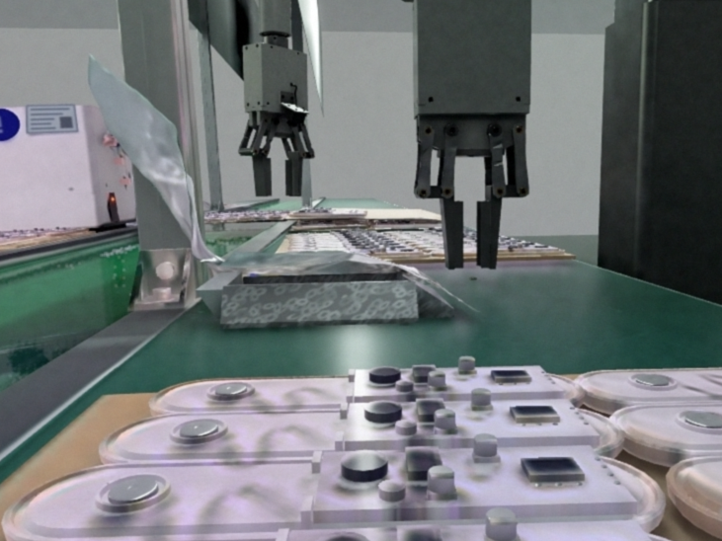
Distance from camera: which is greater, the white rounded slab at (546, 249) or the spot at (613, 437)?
The white rounded slab at (546, 249).
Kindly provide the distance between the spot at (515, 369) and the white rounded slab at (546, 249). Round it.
Approx. 44 cm.
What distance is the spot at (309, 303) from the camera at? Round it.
Approx. 37 cm.
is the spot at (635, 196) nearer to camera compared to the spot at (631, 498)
No.
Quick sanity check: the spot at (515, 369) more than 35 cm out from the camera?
No.
